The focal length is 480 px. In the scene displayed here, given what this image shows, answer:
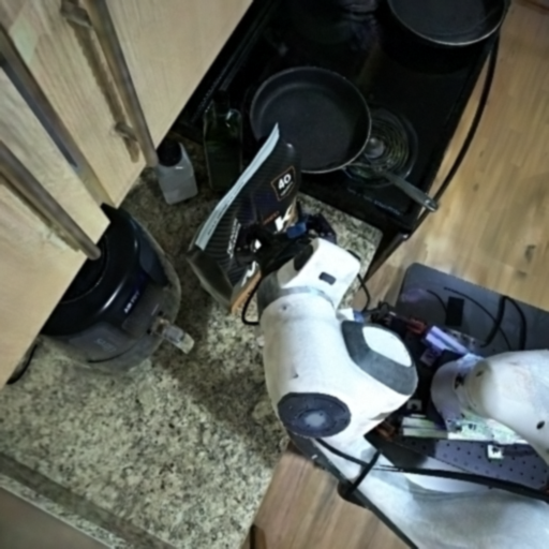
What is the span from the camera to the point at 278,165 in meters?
0.88

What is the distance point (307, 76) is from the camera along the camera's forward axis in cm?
113.7

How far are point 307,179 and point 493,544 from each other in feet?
2.66

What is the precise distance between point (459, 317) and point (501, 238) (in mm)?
1143

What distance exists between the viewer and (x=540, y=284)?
211.0cm

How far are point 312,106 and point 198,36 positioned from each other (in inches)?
27.57

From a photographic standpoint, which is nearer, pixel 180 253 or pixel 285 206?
pixel 285 206

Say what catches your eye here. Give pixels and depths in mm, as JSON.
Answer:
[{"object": "fryer drawer", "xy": [146, 344], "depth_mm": 914}, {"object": "frying pan", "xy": [324, 133], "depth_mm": 1122}, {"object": "dark glass bottle", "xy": [222, 157], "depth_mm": 985}]

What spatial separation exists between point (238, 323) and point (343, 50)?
29.25 inches

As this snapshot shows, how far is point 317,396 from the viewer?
1.430ft

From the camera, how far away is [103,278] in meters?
0.73

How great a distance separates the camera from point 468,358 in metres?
1.07

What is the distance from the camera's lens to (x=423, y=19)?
1233 mm

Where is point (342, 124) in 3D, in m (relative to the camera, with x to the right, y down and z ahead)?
(0.162, -0.356, 1.132)

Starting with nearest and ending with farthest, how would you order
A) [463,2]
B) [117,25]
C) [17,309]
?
1. [117,25]
2. [17,309]
3. [463,2]

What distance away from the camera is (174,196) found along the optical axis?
42.87 inches

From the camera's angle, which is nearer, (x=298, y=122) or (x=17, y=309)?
(x=17, y=309)

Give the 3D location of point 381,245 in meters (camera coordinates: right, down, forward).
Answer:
(0.272, -0.075, 1.213)
